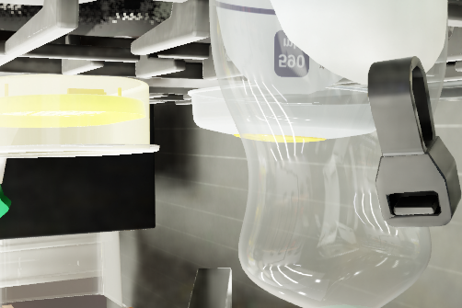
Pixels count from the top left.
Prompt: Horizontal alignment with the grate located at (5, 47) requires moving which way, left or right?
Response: left

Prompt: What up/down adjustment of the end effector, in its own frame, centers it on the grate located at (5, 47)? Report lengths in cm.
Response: up: 2.6

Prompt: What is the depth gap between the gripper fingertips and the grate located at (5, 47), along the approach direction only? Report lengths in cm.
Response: 23.1

